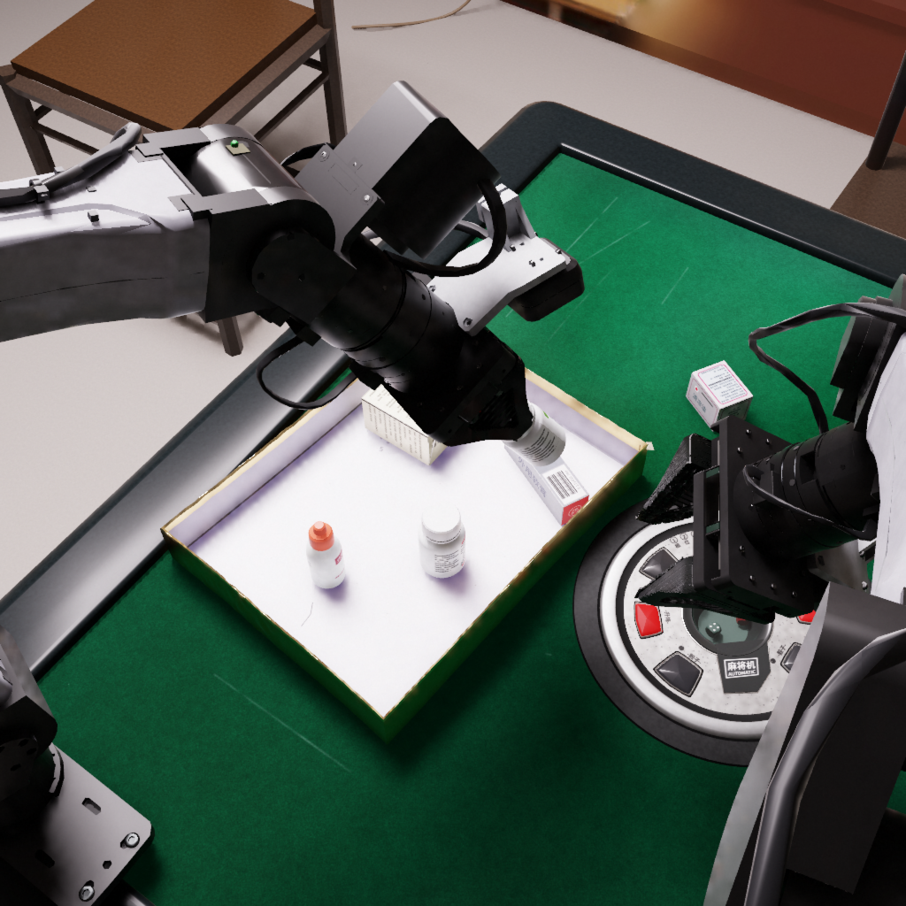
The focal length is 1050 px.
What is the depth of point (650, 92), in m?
2.42
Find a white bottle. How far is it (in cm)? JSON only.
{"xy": [322, 568], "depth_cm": 78.6}
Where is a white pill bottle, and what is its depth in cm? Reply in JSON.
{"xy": [544, 449], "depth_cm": 69.7}
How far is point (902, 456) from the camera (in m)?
0.38
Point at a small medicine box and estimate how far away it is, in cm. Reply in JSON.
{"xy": [715, 392], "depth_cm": 88.7}
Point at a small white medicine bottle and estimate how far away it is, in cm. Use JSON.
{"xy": [445, 560], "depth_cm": 79.3}
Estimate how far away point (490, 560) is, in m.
0.83
